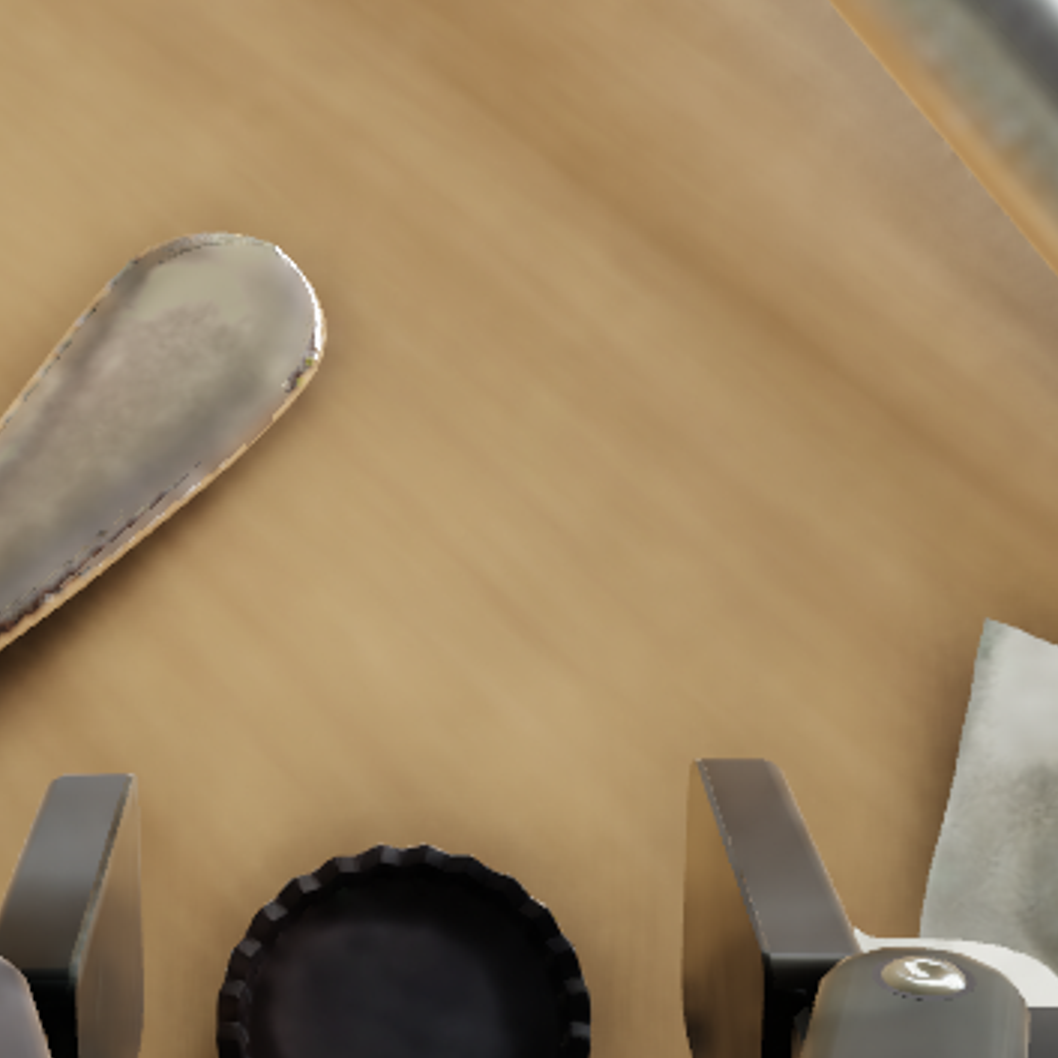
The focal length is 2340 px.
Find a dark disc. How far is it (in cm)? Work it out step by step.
Pixel: (382, 1029)
Endpoints: (216, 1025), (593, 1025)
Apparent size = 593 - 216 = 377 px
Real size ≈ 3.2 cm
Depth = focal length · real size / apparent size = 2340 · 3.2 / 377 = 19.9 cm
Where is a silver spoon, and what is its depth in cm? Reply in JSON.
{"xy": [163, 403], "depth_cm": 23.4}
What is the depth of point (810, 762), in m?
0.22
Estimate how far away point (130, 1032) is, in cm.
17.1
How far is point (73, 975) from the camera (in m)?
0.14
